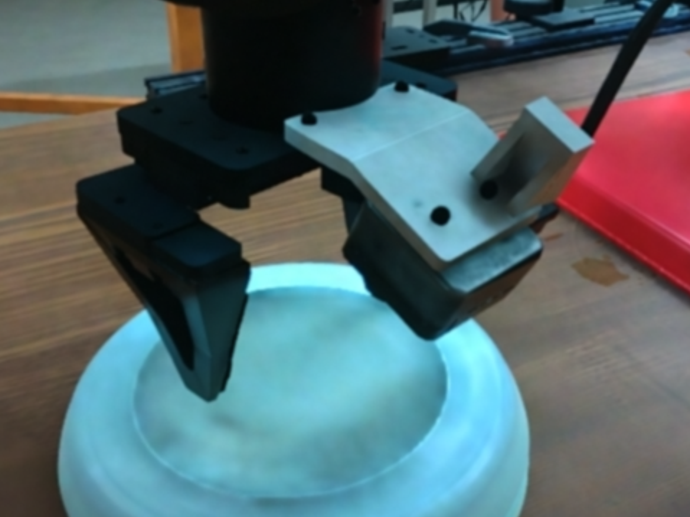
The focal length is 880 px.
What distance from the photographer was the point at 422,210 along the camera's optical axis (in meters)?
0.238

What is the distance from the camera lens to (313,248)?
503 mm

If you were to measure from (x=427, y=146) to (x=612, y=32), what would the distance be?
0.662 metres

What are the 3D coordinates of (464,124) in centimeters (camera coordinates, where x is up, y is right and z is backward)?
(4.0, 3.6, -26.8)

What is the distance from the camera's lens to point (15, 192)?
560mm

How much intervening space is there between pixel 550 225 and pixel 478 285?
31.0 cm

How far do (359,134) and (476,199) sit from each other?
0.127ft

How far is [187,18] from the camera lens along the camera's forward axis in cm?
117.9

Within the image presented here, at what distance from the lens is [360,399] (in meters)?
0.328

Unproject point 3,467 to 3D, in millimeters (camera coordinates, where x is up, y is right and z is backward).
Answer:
(-83, -136, -347)

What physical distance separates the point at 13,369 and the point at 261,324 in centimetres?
12.4

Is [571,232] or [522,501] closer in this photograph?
[522,501]

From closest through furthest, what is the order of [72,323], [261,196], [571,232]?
[72,323] → [571,232] → [261,196]

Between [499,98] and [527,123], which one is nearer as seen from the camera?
[527,123]

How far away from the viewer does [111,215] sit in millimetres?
271

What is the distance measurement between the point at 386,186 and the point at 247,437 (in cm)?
12.1

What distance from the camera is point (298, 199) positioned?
55.7 cm

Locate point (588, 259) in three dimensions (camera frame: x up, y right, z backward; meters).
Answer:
(-0.001, 0.137, -0.496)

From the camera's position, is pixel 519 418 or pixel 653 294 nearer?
pixel 519 418

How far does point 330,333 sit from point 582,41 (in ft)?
1.883

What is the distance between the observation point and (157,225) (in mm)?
265

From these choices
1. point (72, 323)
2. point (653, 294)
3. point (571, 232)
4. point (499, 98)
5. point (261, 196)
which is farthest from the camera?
point (499, 98)

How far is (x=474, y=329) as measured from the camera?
36.2 centimetres
